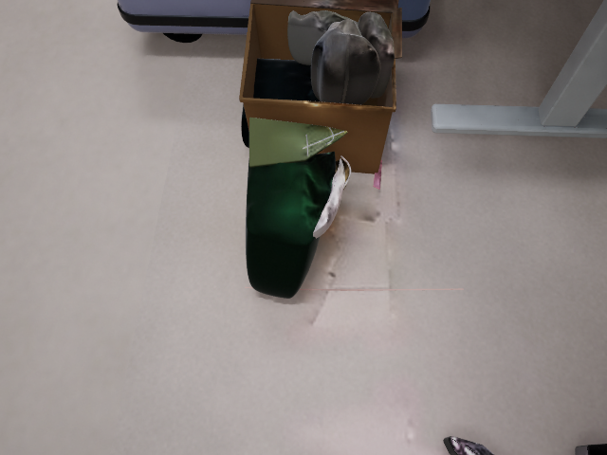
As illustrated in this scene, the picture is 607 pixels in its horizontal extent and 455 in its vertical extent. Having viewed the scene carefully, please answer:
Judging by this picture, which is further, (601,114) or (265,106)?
(601,114)

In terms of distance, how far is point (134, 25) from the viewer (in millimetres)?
1201

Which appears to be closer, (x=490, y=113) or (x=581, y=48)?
(x=581, y=48)

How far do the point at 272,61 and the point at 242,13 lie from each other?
0.15m

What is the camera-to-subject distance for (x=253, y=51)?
3.505 ft

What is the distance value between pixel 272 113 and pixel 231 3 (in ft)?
1.08

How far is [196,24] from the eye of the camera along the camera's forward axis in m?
1.18

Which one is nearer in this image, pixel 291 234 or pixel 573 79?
pixel 291 234

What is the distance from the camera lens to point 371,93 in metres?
1.00

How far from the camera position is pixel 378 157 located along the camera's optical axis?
108.0 centimetres

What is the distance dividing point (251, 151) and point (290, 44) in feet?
0.94

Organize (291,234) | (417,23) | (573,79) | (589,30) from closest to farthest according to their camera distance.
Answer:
(291,234), (589,30), (573,79), (417,23)

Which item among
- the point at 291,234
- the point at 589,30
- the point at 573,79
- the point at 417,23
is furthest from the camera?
the point at 417,23

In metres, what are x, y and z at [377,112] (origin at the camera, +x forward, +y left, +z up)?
(0.946, -0.137, 0.214)

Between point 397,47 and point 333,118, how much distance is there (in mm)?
189

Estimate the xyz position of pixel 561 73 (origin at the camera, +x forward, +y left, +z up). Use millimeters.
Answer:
(1057, -537, 320)

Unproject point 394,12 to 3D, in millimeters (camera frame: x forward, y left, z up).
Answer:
(1034, -184, 437)

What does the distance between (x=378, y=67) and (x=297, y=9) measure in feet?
0.78

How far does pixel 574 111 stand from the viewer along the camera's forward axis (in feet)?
3.62

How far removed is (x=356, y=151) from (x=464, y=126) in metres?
0.28

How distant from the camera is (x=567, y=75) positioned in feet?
3.38

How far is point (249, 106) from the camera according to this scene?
3.175ft

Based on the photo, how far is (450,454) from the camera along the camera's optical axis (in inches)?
34.51
